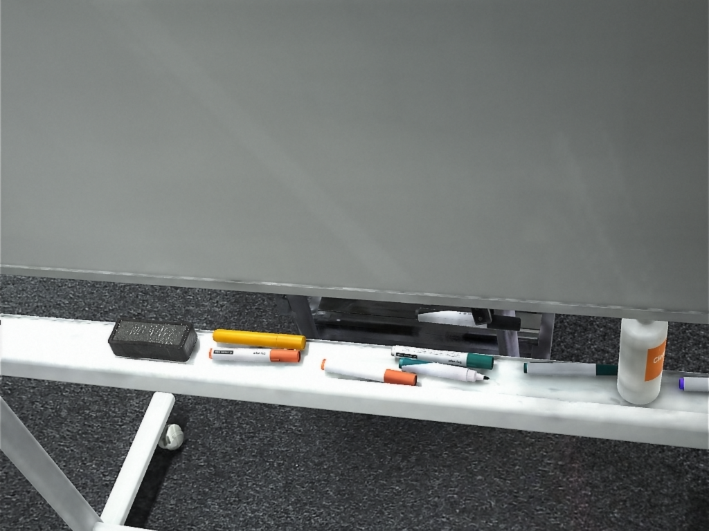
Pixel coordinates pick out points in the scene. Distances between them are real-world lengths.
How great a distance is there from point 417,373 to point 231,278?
30.4 cm

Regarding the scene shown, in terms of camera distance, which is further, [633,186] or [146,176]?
[146,176]

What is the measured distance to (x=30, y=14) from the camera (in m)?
0.862

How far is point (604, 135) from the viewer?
818 millimetres

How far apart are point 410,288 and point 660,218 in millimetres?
296

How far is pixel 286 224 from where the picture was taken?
101.4 centimetres

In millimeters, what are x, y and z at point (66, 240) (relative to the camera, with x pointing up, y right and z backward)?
(31, -356, -1134)

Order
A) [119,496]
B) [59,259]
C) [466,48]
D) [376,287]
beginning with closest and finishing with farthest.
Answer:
[466,48] → [376,287] → [59,259] → [119,496]

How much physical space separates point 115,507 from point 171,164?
122.2 cm

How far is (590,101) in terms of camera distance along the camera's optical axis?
79.3 cm

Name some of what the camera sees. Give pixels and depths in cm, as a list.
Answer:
- black eraser [180, 333]: 134.1 cm
- uncapped marker [433, 370]: 123.9 cm
- white bottle [646, 384]: 113.1 cm
- yellow-orange marker [219, 333]: 134.3 cm
- white marker [346, 368]: 126.4 cm

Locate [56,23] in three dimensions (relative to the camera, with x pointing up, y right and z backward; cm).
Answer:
(22.8, -28.1, -86.3)

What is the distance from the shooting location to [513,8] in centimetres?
74.0

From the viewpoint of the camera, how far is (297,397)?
126.9 centimetres

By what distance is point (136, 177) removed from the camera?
1011mm

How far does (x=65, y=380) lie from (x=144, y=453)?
2.353 feet

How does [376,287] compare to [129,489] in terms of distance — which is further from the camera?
[129,489]

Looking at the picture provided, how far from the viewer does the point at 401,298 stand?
1065mm
